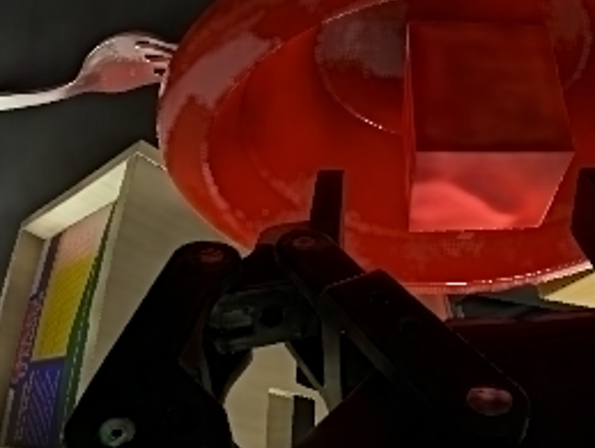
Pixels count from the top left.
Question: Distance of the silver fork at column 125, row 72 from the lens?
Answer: Along the camera's viewing axis, the silver fork at column 125, row 72 is 8.0 in out.

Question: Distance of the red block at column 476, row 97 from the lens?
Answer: Along the camera's viewing axis, the red block at column 476, row 97 is 6.3 in out.

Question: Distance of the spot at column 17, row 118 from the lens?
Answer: Along the camera's viewing axis, the spot at column 17, row 118 is 9.5 in out.

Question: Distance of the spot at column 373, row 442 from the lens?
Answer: Along the camera's viewing axis, the spot at column 373, row 442 is 3.0 in out.

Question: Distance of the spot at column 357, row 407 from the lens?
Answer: Along the camera's viewing axis, the spot at column 357, row 407 is 3.2 in out.

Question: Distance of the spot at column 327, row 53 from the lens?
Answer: Along the camera's viewing axis, the spot at column 327, row 53 is 7.5 in out.

